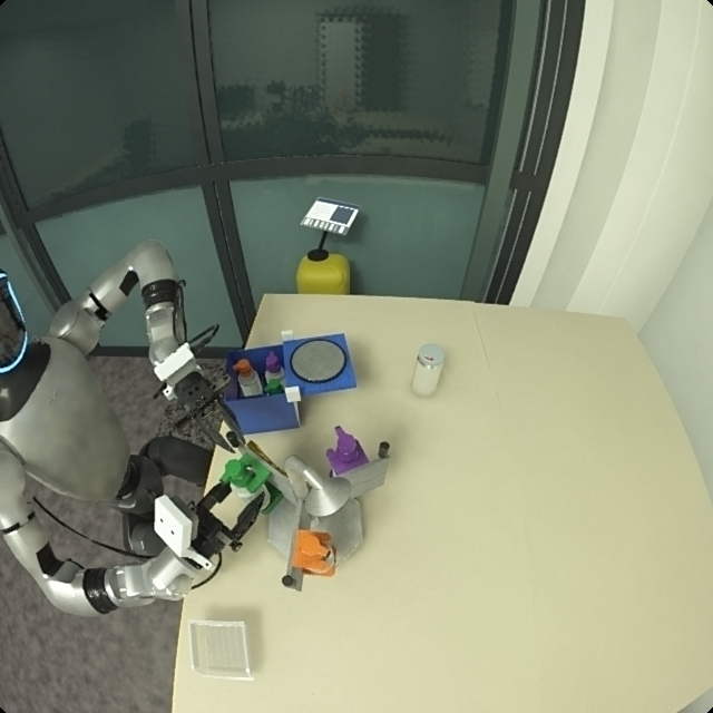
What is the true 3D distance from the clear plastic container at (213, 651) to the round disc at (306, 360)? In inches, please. 21.2 inches
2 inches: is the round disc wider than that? Yes
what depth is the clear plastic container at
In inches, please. 14.6 inches
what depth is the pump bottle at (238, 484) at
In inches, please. 15.3 inches
